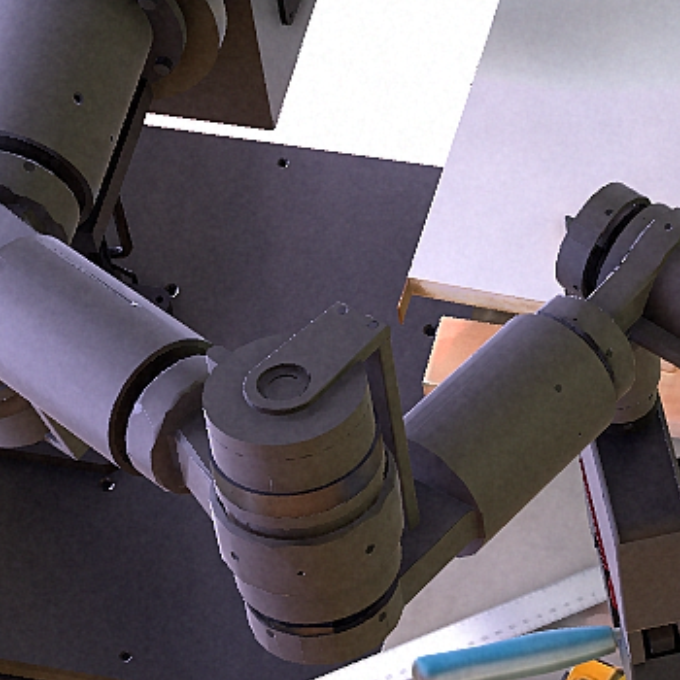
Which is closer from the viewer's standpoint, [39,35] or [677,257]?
[677,257]

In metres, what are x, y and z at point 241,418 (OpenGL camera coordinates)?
(-0.043, -0.034, -1.368)

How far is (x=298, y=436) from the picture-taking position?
135.5cm

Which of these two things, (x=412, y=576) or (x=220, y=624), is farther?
(x=220, y=624)

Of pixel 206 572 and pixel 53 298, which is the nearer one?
pixel 53 298

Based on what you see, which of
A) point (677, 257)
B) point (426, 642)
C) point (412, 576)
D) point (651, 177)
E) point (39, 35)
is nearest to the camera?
point (412, 576)

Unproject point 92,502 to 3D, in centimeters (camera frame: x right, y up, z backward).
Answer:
(-19.4, -12.7, -245.1)

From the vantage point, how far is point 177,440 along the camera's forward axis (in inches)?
57.04

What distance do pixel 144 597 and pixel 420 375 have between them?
28.6 cm

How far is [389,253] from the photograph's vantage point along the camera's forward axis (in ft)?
8.39

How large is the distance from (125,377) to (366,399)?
0.469 feet

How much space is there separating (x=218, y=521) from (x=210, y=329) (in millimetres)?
1129

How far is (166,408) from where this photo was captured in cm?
144.8

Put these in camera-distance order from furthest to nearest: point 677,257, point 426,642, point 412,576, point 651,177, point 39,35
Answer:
point 651,177 > point 426,642 > point 39,35 > point 677,257 > point 412,576

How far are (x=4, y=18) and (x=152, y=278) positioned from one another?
2.828 feet

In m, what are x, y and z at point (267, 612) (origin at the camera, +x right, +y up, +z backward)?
(-0.033, -0.125, -1.428)

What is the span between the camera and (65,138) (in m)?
1.67

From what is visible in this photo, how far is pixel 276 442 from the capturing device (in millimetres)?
1354

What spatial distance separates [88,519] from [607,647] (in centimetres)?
59.5

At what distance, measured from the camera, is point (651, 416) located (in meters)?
1.74

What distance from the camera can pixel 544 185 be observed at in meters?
2.29

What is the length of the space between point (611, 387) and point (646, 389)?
177 mm

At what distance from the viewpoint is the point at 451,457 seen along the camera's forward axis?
147.6 cm
